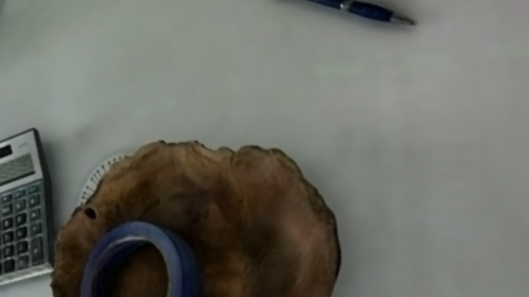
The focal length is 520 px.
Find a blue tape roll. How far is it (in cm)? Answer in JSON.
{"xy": [103, 269], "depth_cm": 40.3}
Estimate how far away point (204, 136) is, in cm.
44.8
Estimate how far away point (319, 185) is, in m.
0.388
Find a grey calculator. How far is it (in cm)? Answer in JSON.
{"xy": [3, 197], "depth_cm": 52.5}
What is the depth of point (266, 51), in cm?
43.9
